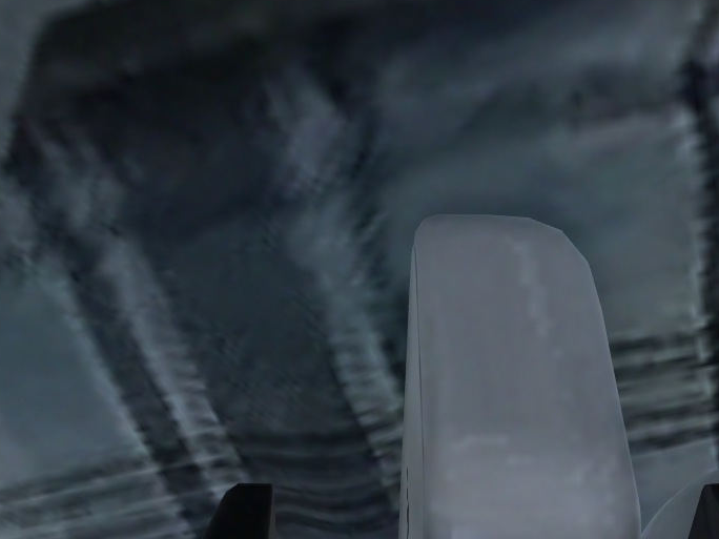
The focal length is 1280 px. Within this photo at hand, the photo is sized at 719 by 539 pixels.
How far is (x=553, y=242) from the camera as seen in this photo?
0.106m

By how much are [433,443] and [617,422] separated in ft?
0.048

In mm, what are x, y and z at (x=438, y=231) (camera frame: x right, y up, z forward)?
(7, 3, 106)

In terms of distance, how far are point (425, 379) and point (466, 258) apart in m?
0.013

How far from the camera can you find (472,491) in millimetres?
86

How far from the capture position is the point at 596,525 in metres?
0.087

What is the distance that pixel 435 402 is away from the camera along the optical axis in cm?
9.1

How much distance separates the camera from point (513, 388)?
0.092 metres

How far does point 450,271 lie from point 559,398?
0.051ft

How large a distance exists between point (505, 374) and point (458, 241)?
16mm

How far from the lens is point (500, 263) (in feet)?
0.336

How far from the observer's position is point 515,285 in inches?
3.96

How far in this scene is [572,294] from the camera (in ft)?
0.333

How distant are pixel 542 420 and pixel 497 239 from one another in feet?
0.066

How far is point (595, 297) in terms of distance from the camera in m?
0.105

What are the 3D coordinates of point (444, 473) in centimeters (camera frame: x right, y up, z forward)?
(0.6, -1.4, 8.7)

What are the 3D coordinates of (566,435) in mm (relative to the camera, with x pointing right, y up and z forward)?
(14, -12, 89)
